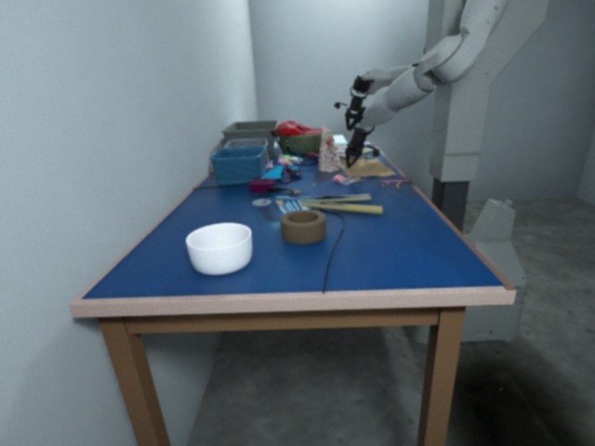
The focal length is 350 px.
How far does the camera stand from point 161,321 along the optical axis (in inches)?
29.55

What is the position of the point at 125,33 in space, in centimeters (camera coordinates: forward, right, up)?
(99.2, -47.0, 52.0)

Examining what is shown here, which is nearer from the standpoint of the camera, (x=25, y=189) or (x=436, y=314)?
(x=25, y=189)

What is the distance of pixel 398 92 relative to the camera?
1163 millimetres

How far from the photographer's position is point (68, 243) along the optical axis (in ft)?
2.417

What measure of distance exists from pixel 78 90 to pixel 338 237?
2.201 ft

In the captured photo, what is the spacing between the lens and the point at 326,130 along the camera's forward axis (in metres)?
1.482

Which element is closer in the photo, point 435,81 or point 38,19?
point 38,19

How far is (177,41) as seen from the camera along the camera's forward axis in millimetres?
1368

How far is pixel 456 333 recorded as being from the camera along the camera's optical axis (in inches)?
28.56

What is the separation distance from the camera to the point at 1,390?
0.575m

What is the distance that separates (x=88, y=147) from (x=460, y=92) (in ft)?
4.225

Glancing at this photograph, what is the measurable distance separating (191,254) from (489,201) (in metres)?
1.468

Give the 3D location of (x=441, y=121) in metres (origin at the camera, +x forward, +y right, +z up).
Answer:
(1.487, 0.613, 0.433)

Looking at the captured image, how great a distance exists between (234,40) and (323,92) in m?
1.077

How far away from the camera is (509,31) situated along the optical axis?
128.9 centimetres

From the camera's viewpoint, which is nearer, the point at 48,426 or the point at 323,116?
the point at 48,426
